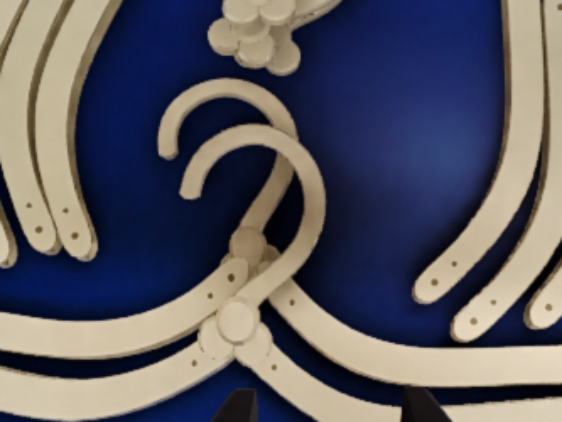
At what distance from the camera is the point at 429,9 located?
0.282 meters

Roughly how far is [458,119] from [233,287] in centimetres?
9.7

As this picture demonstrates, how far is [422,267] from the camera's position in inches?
10.29

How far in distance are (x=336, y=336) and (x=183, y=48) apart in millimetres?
115

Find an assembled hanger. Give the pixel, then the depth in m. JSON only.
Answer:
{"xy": [238, 328], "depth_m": 0.246}

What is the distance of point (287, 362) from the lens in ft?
0.807

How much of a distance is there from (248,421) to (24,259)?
189 millimetres

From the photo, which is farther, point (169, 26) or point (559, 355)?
point (169, 26)

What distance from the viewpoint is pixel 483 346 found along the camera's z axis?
25.5 cm

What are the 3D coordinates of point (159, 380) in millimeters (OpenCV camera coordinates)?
(-37, 52, 247)

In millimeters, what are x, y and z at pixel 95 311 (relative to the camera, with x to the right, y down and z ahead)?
(-60, 33, 263)

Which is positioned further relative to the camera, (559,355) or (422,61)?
(422,61)

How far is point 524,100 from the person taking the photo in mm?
261

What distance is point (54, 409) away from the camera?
0.808ft

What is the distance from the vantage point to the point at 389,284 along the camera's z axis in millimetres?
261

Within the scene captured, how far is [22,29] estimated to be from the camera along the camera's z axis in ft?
0.902

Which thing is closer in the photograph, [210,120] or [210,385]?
[210,385]

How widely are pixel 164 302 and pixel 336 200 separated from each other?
0.217 feet
